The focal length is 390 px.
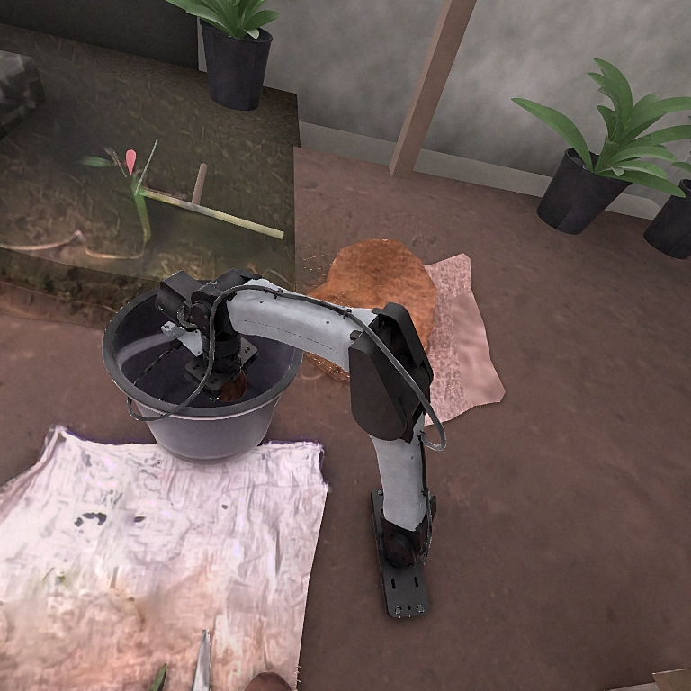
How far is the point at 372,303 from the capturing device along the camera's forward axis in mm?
1070

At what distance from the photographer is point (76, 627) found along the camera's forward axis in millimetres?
526

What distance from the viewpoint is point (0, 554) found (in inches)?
21.88

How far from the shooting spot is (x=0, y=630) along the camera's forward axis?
50.7cm

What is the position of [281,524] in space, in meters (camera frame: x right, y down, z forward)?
(-0.110, 0.306, 0.674)

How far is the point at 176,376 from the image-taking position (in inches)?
30.57

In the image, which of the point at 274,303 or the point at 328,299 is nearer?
the point at 274,303

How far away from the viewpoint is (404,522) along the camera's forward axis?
549mm

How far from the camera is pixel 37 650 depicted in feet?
1.65

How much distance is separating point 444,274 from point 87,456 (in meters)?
1.07

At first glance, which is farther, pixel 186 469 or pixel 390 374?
pixel 186 469

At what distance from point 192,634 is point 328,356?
0.45m

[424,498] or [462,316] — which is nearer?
[424,498]

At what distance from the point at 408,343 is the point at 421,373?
0.147ft

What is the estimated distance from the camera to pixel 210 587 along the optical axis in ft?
1.94

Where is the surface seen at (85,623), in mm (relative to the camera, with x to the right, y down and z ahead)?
(-352, 376, 531)

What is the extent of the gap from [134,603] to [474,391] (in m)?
0.79
